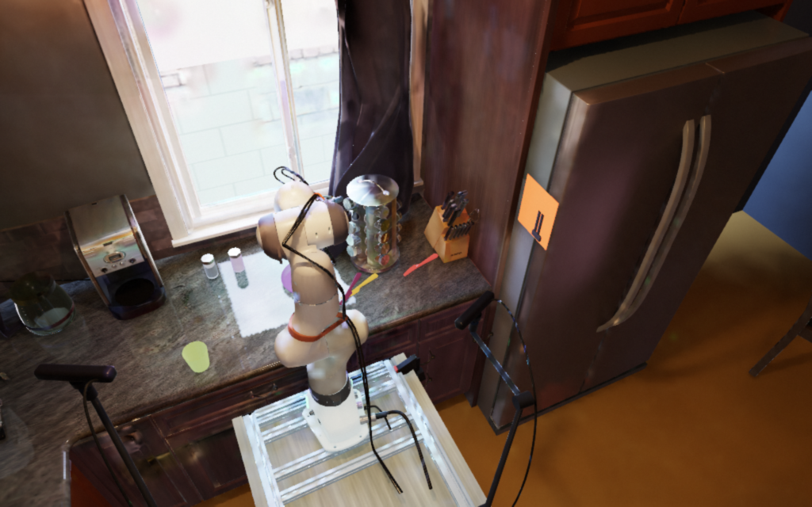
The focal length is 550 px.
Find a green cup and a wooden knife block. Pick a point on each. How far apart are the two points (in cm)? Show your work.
Green cup: pixel (200, 353), depth ≈ 180.6 cm
Wooden knife block: pixel (444, 234), depth ≈ 209.5 cm
Offset across the image ≈ 90.9 cm
Depth offset = 209.5 − 180.6 = 28.9 cm
Distance = √(offset across the image² + depth offset²) = √(90.9² + 28.9²) = 95.4 cm
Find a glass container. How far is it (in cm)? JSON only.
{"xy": [26, 286], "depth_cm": 179.1}
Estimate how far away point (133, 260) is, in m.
1.804
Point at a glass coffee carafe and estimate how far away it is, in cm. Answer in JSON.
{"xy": [54, 320], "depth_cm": 184.3}
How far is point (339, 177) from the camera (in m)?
2.175
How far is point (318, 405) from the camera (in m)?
1.606
